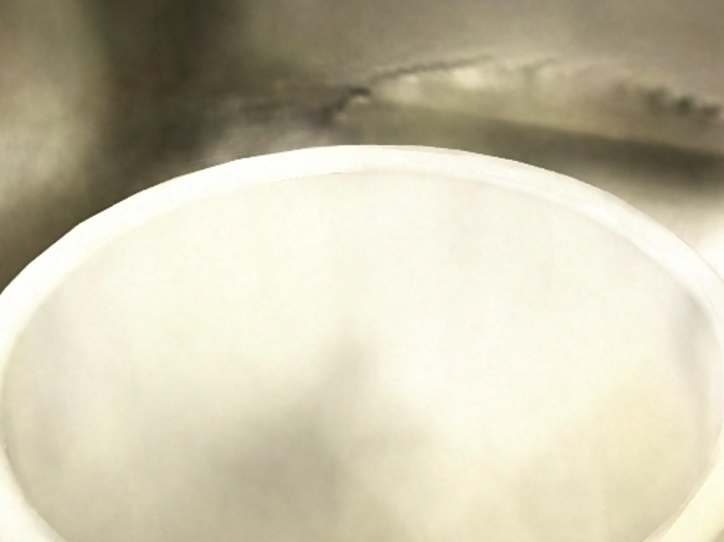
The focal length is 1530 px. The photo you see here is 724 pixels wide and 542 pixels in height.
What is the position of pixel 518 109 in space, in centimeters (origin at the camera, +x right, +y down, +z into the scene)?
(3.0, -3.1, 29.5)

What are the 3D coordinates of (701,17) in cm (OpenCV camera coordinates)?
(6.1, -4.5, 26.9)

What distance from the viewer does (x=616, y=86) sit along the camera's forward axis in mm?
285

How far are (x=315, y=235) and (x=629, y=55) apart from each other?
110 millimetres

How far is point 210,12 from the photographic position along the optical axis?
0.297 metres

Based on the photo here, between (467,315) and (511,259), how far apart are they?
0.011 metres

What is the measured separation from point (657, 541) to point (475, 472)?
7.5 centimetres

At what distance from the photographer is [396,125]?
305 mm

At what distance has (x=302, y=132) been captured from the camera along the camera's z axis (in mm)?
310

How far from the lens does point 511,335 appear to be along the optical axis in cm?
19.3

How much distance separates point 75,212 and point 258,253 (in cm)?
11.4

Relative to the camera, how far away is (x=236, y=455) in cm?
20.3

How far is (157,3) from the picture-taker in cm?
29.2

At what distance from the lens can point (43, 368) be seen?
168 mm

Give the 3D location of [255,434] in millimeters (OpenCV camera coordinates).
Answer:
(-14, 22, 203)

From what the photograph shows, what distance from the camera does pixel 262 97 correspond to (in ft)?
1.014
